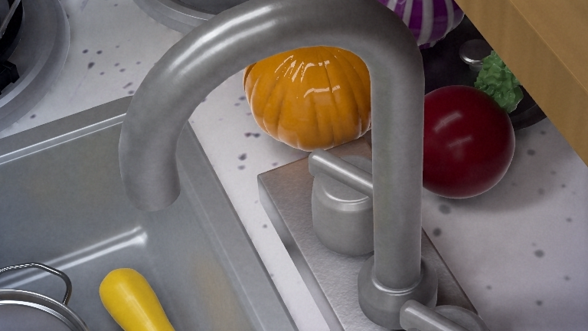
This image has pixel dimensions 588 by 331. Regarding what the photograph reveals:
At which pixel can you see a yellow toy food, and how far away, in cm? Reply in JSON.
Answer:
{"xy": [119, 288], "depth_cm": 57.0}

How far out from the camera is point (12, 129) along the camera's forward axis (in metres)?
0.59

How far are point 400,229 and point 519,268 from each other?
93 mm

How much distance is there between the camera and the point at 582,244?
527 millimetres

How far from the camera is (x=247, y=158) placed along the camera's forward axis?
56.9 centimetres

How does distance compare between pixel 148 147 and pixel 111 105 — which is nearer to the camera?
pixel 148 147

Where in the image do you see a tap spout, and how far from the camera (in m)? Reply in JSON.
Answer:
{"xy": [184, 67], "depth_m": 0.357}

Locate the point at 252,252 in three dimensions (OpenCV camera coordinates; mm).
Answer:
(-17, 36, 529)

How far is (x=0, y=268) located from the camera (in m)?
0.57

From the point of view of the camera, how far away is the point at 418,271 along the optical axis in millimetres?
472

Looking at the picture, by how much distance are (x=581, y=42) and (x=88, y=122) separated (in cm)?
41.0

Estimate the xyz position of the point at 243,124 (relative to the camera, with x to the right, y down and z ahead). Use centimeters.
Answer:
(-2.3, -1.9, 58.3)

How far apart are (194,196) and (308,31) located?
20.1cm

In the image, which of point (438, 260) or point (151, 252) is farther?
point (151, 252)

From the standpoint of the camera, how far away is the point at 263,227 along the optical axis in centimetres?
54.2

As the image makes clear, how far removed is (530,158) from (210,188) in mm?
139

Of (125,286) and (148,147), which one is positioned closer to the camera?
(148,147)

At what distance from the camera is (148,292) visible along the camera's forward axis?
57.2 centimetres

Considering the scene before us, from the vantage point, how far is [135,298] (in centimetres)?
56.7
